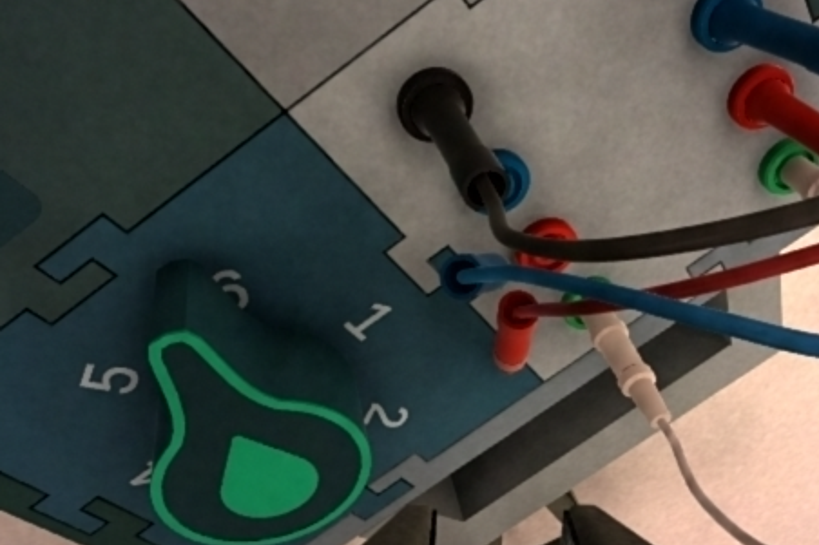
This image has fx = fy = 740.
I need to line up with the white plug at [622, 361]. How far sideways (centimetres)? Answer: right: 3 centimeters
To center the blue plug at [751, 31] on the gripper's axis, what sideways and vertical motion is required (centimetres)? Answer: right: 5 centimeters and up: 7 centimeters
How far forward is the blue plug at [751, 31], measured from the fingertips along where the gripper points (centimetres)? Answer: 5 centimeters
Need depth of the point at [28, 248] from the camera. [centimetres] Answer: 13 centimeters
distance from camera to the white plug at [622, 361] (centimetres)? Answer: 16 centimeters
